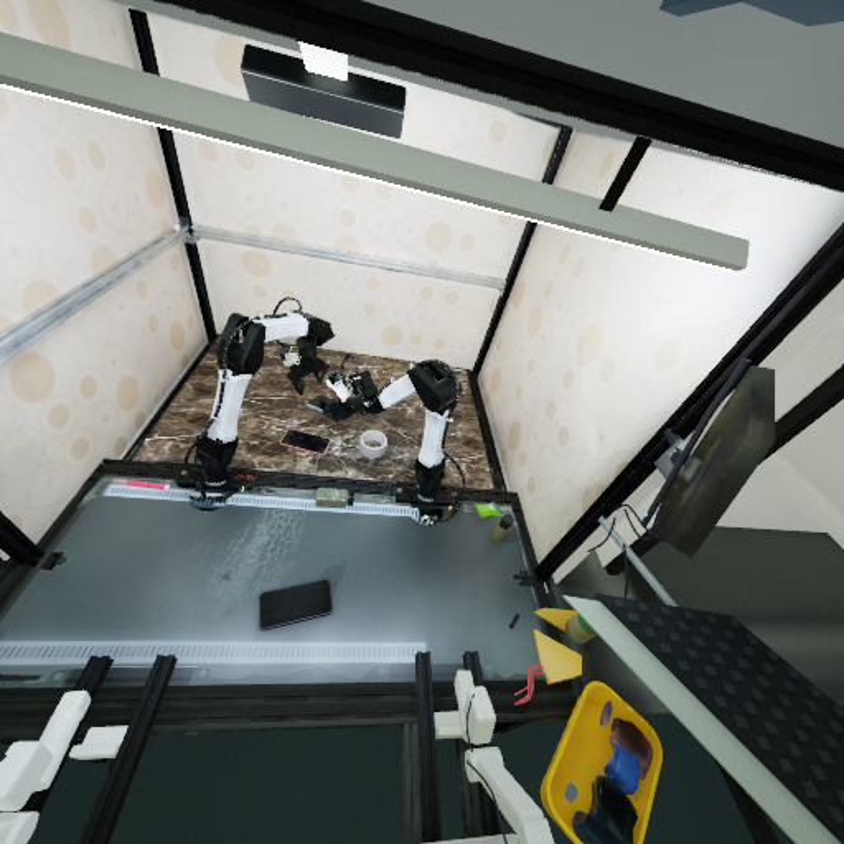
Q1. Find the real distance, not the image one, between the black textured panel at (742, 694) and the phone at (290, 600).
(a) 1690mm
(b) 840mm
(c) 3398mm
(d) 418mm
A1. (b) 840mm

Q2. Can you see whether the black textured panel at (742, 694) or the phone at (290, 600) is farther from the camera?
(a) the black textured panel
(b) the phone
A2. (b) the phone

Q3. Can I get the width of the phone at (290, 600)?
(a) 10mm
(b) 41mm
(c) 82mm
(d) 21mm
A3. (c) 82mm

